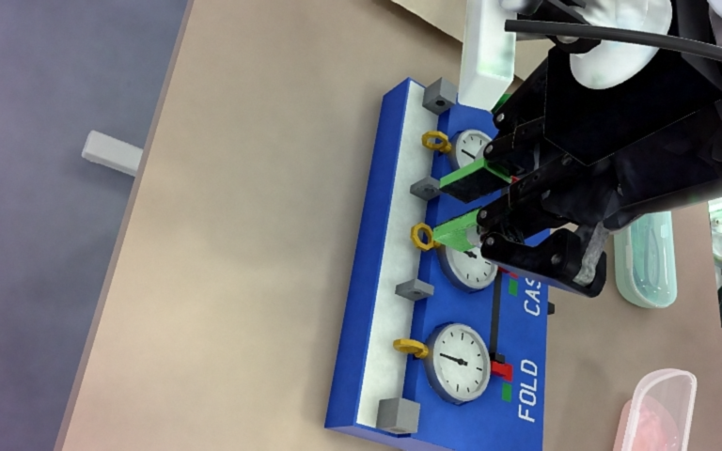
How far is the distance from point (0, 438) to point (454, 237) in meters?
0.992

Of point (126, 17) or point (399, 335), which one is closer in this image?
point (399, 335)

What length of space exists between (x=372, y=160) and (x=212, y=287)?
0.154 metres

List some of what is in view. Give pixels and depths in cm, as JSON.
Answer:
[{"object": "round dial", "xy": [446, 370], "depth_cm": 38.9}]

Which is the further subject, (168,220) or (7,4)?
(7,4)

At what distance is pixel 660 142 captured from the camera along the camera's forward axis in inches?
9.89

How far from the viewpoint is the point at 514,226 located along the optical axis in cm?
34.0

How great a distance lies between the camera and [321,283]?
415 mm

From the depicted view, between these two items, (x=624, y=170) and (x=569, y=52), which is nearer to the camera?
(x=569, y=52)

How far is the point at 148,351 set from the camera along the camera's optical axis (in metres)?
0.342

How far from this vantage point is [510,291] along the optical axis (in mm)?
447

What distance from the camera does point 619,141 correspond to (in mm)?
256

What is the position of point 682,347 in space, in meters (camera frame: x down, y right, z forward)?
(0.116, 0.306, 0.627)

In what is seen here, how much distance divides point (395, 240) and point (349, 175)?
0.064m

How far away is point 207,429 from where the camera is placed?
0.348 m

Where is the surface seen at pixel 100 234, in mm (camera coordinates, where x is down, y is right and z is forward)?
(17, -491, 1238)

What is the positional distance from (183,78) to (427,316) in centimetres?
20.7

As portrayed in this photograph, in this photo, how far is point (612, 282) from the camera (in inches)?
23.35
